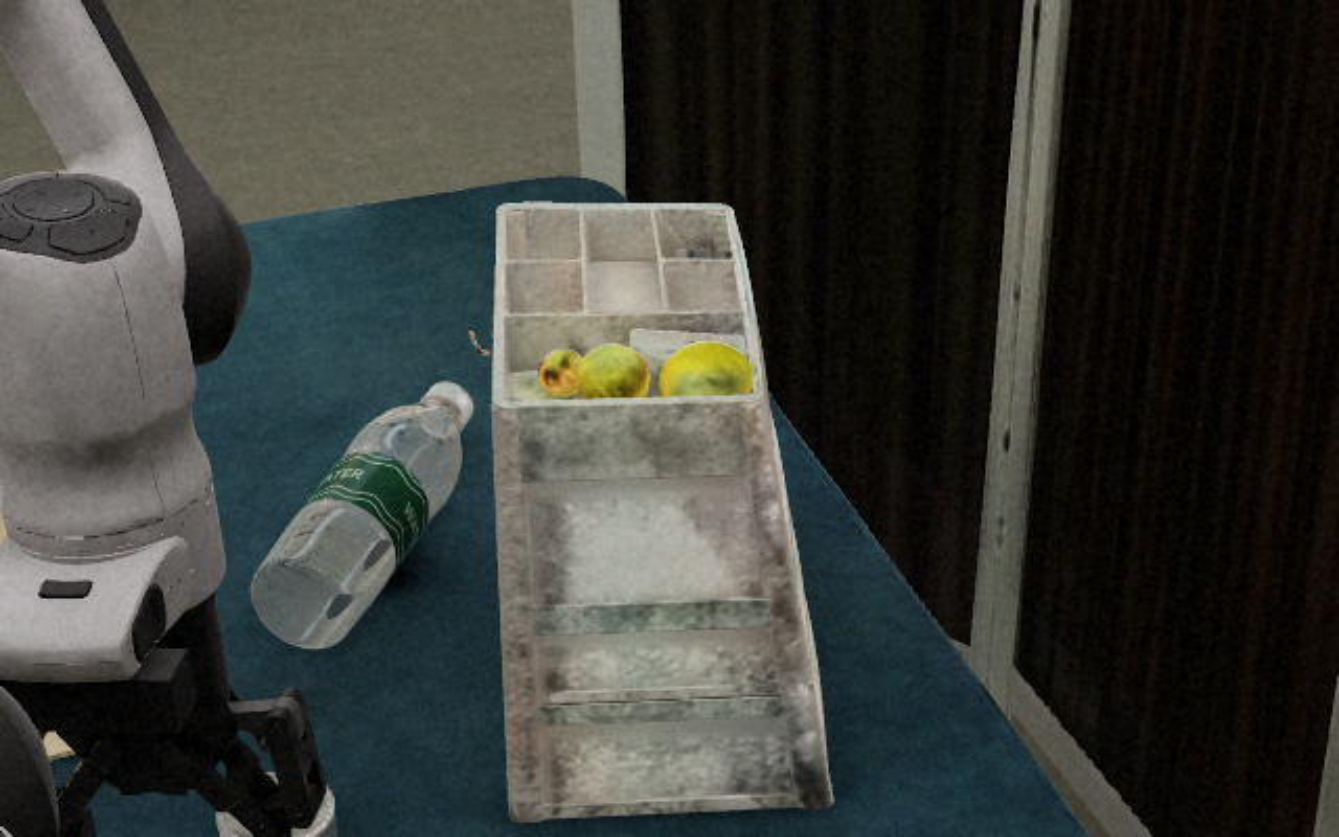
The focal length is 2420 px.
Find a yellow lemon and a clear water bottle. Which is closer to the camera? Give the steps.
Yellow lemon: pixel (681, 369), depth ≈ 110.7 cm
Clear water bottle: pixel (371, 476), depth ≈ 139.1 cm
Comparison: 110.7 < 139.1
Closer: yellow lemon
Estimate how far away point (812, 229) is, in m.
2.320
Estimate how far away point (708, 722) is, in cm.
120.1
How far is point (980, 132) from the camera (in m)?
2.129
